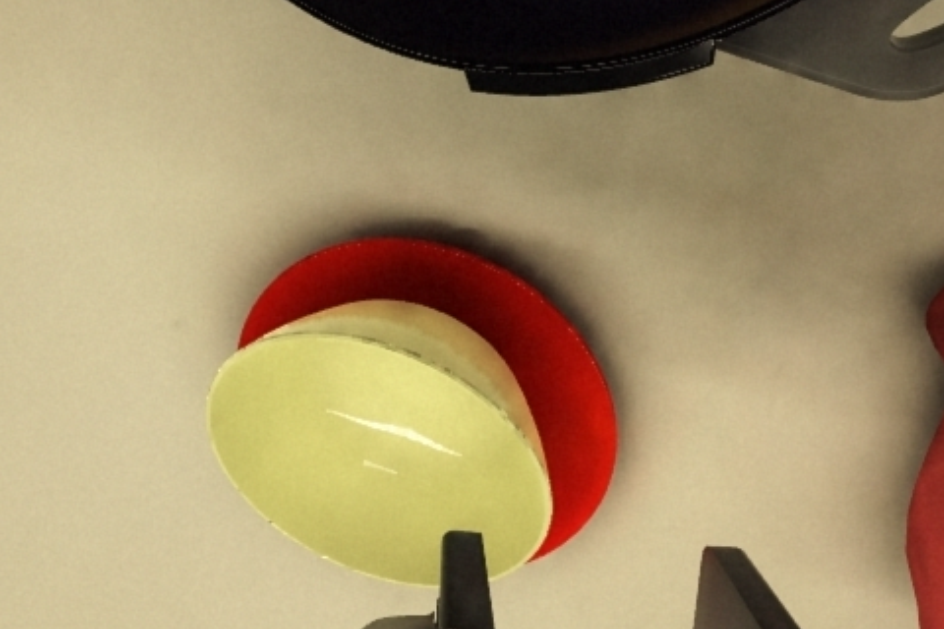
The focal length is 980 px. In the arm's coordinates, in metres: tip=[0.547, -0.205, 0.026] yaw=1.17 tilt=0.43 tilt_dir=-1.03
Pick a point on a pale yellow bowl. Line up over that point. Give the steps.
Pale yellow bowl: pixel (305, 445)
Spot straight below the gripper: (637, 366)
Gap right in the picture ≈ -0.077 m
Gap up in the picture ≈ -0.031 m
Picture right, in the arm's axes = (cos(yaw), sin(yaw)) = (cos(1.17), sin(1.17)) = (0.390, 0.921)
Picture up, in the arm's axes = (-sin(yaw), cos(yaw)) = (-0.921, 0.390)
Move = gap right × picture right + gap up × picture up = -0.077 × (0.390, 0.921) + (-0.031) × (-0.921, 0.390) = (-0.001, -0.083) m
Target = tip + move = (0.547, -0.205) + (-0.001, -0.083) = (0.546, -0.288) m
Length of the move = √((-0.001)² + (-0.083)²) = 0.083 m
Lined up before the move (within 0.02 m)? 0.083 ≥ 0.02, so no
